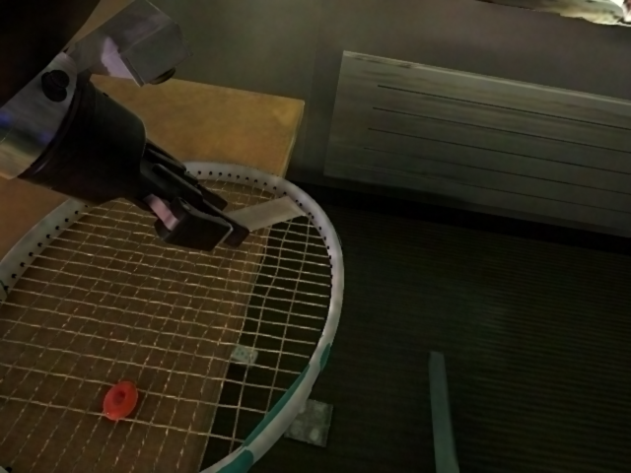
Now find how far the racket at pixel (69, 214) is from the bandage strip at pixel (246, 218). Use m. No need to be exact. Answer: 0.16 meters
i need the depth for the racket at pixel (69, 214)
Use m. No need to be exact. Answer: 0.39 meters
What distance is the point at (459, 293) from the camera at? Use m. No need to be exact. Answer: 1.48 meters
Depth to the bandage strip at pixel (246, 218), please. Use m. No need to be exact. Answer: 0.42 meters
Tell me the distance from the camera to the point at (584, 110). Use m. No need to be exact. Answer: 1.36 meters
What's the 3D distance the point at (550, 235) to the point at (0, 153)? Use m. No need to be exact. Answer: 1.92 meters
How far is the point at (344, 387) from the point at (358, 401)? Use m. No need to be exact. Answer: 0.05 meters
